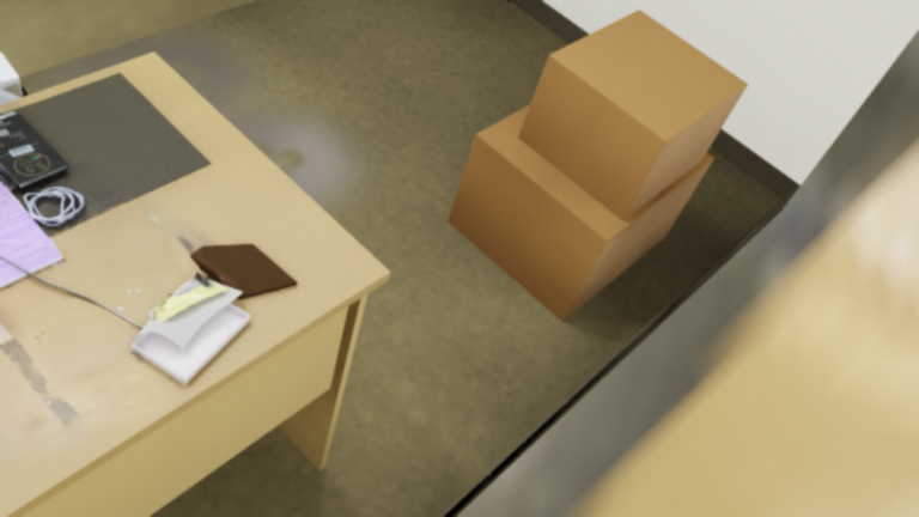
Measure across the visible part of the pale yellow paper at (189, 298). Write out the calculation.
True size ~ 11.9 cm
Edge pixels: (150, 318), (218, 284)
Size in pixels = sqrt((218 - 150)**2 + (318 - 284)**2) = 76 px
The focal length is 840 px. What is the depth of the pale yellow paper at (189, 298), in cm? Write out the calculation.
Distance from the camera = focal length * true size / size in pixels = 840 * 11.9 / 76 = 131.5 cm
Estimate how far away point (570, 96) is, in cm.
226.9
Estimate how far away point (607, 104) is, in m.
2.198
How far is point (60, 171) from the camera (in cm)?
148.3
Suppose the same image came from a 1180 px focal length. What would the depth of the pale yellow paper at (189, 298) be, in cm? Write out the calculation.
Distance from the camera = focal length * true size / size in pixels = 1180 * 11.9 / 76 = 184.8 cm
